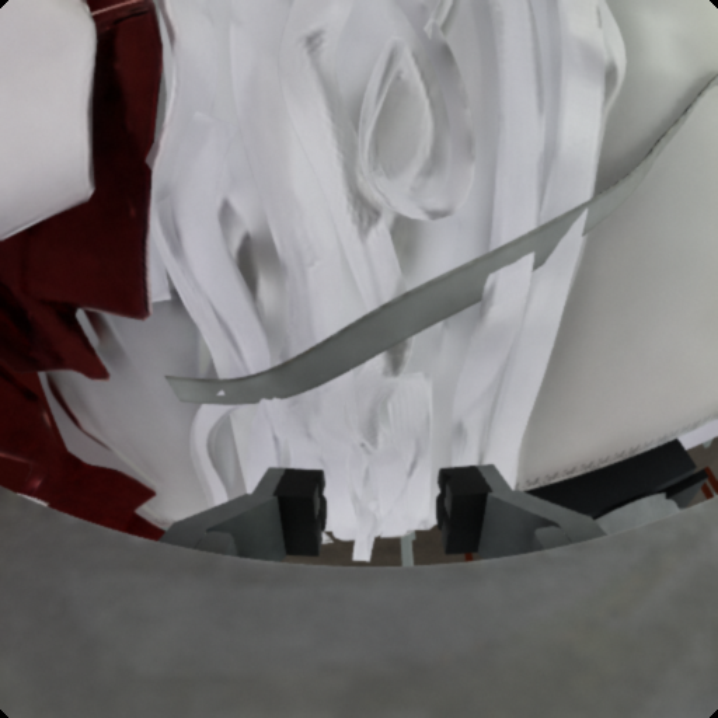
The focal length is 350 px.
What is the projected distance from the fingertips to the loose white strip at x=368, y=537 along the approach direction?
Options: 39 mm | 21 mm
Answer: 39 mm
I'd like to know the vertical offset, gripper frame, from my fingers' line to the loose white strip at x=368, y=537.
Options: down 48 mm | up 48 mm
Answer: down 48 mm
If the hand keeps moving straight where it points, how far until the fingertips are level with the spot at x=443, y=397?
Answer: 9 mm
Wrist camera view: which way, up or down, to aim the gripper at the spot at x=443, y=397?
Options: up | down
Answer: up
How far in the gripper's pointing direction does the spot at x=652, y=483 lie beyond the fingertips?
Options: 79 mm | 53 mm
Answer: 79 mm
